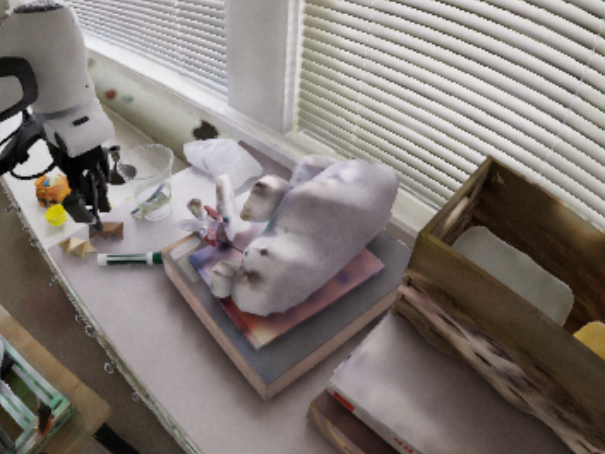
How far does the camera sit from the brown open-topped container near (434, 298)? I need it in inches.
14.4 in
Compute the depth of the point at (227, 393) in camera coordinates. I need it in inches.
18.1 in
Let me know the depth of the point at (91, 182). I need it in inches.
20.6 in
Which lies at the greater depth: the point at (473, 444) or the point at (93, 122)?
The point at (93, 122)
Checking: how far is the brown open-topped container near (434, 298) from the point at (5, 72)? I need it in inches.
19.8 in
